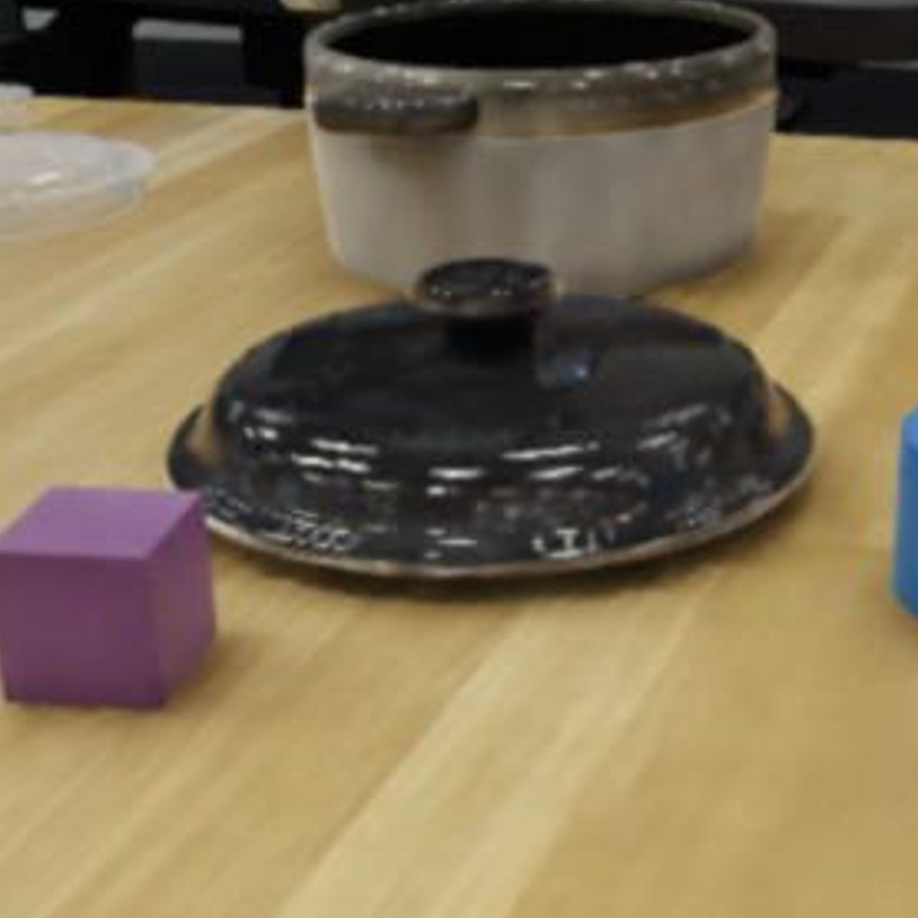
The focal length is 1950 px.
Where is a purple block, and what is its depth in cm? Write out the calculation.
Pixel: (127, 594)
Endpoints: (96, 708), (105, 487)
Span in pixels = √((105 − 96)² + (708 − 487)²) = 221 px
True span ≈ 3.5 cm
Depth = focal length × true span ÷ span in pixels = 1950 × 3.5 ÷ 221 = 30.9 cm
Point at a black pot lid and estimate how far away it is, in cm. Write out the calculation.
Pixel: (681, 449)
Endpoints: (185, 419), (811, 419)
Span in pixels = 811 − 185 = 626 px
True span ≈ 11.9 cm
Depth = focal length × true span ÷ span in pixels = 1950 × 11.9 ÷ 626 = 37.1 cm
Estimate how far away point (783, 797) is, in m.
0.267
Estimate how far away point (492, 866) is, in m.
0.252
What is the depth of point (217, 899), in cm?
24.7
